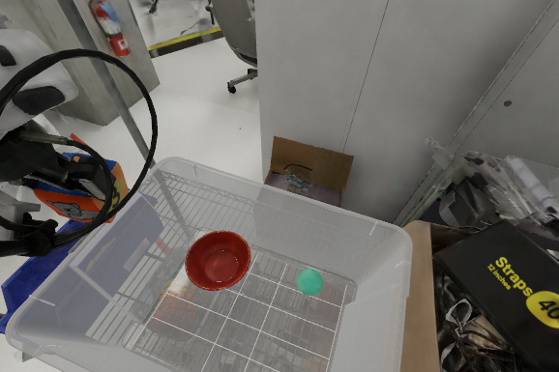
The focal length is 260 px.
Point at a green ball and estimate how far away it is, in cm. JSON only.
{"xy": [306, 285], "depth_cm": 61.3}
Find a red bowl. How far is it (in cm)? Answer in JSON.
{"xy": [212, 255], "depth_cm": 69.6}
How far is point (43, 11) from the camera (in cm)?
145.3
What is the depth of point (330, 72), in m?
1.059
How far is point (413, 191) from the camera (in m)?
1.353
